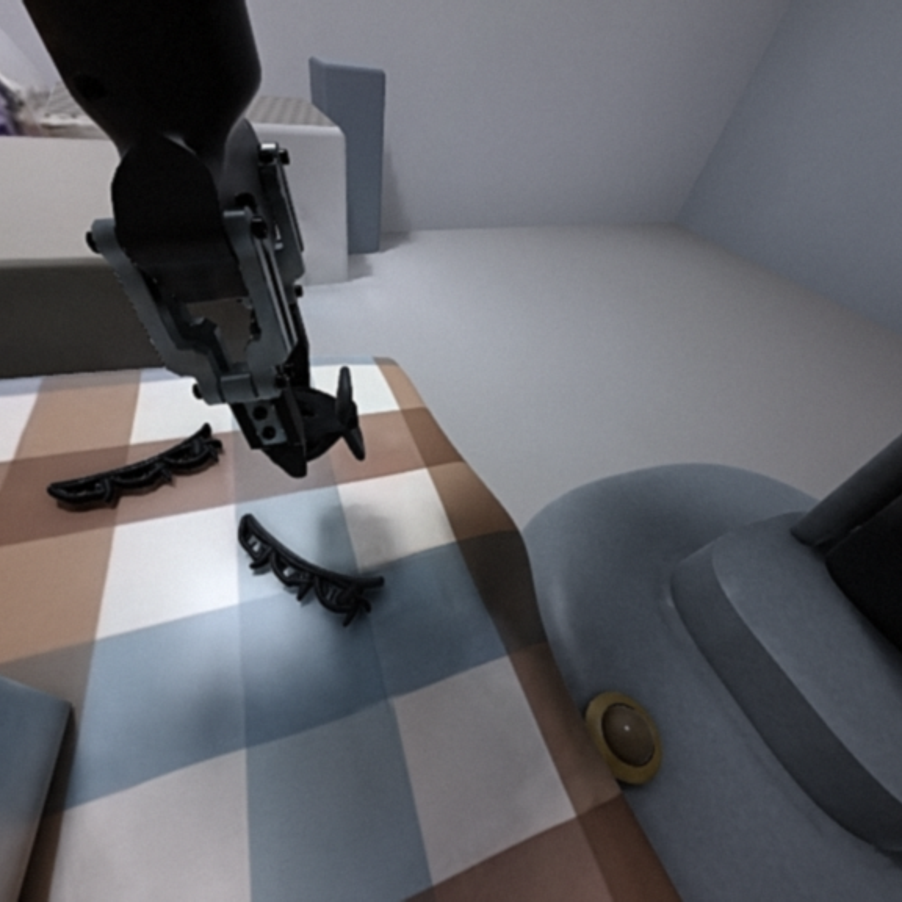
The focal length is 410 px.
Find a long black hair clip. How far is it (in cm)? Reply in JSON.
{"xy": [274, 550], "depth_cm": 23.0}
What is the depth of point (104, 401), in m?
0.300
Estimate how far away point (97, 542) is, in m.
0.229
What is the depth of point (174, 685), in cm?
18.9
